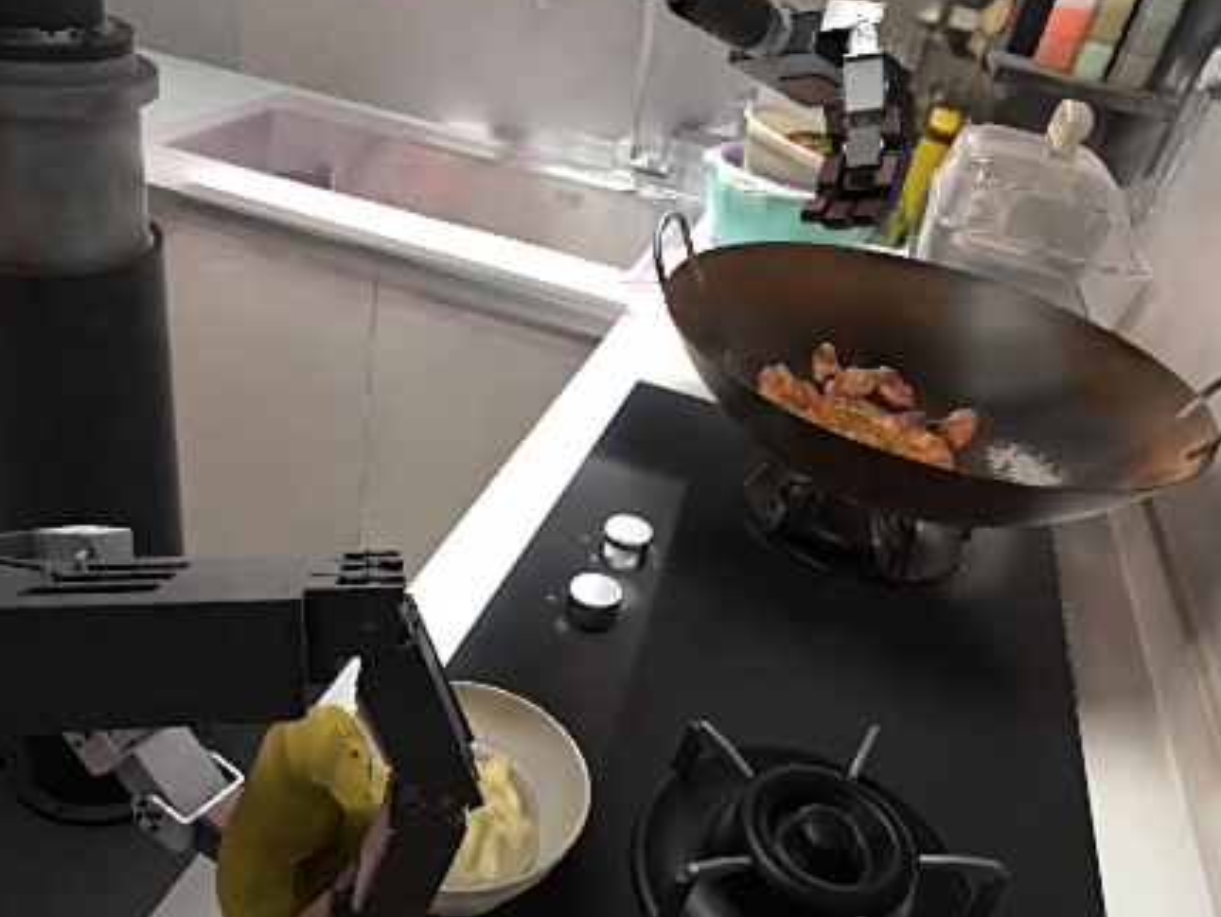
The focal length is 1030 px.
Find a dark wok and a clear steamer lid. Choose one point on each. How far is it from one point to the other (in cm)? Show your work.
Dark wok: at (1003, 347), depth ≈ 100.5 cm
Clear steamer lid: at (986, 163), depth ≈ 106.3 cm
Offset in the image plane ≈ 20.3 cm
Depth offset = 106.3 - 100.5 = 5.8 cm
Total distance = sqrt(offset in the image plane^2 + depth offset^2) = sqrt(20.3^2 + 5.8^2) = 21.1 cm
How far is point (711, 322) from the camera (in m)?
0.943
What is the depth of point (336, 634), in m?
0.312
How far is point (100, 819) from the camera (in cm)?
101.3
